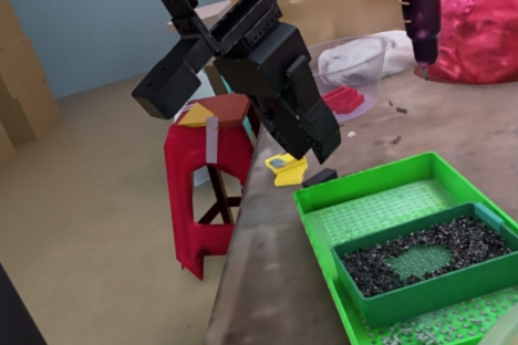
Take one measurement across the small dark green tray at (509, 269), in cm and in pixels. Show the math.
True span ≈ 12.4 cm
Opposite edges: (346, 288), (517, 235)
Span in pixels = √((517 - 346)² + (288 - 235)²) = 179 px
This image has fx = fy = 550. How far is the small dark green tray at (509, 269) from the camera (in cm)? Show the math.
Distance = focal length × true span / span in pixels = 550 × 12.4 / 179 = 38.1 cm
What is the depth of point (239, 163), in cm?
159.3
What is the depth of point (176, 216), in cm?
177.6
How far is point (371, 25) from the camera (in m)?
0.969
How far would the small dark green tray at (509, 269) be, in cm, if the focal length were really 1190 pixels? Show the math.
Distance = focal length × true span / span in pixels = 1190 × 12.4 / 179 = 82.4 cm
